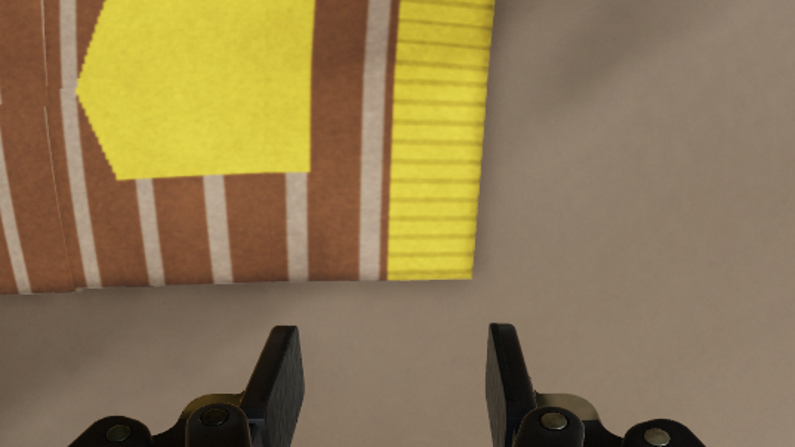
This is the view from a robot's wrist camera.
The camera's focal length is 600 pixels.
fingertips to the spot at pixel <739, 83> along approach axis	10.0 cm.
the spot at pixel <333, 3> fingertip range	11.3 cm.
the spot at pixel <739, 83> up/down from approach axis (gripper frame)	6.3 cm up.
